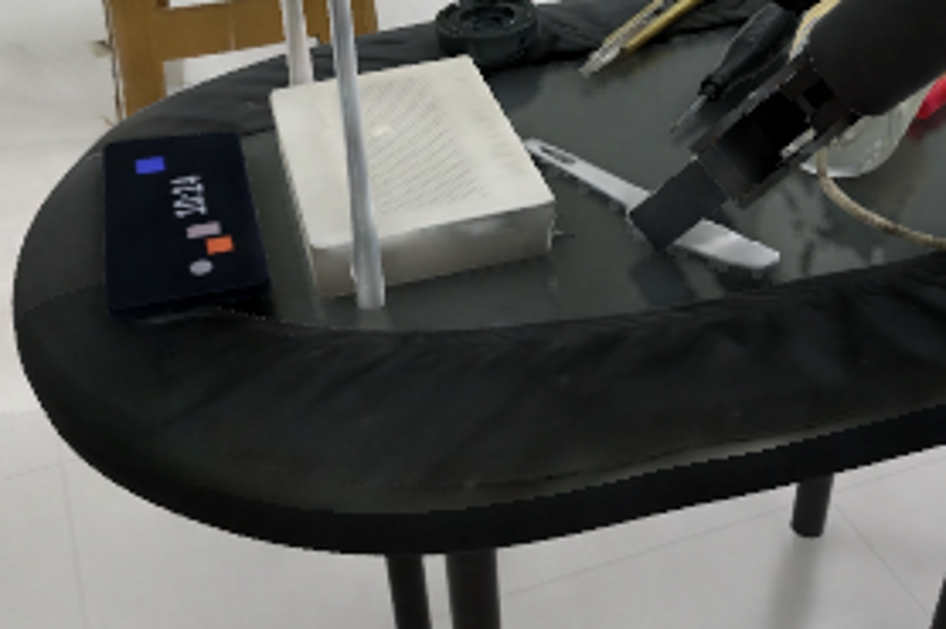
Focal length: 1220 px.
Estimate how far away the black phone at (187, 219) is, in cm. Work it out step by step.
Physical span ≈ 6.7 cm
Edges: (105, 234), (255, 208)
Span in pixels = √((255 - 105)² + (234 - 208)²) = 152 px
Distance = focal length · physical span / span in pixels = 1220 · 6.7 / 152 = 53.8 cm
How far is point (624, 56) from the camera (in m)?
0.665
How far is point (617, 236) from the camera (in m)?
0.542
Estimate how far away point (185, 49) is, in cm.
149.1
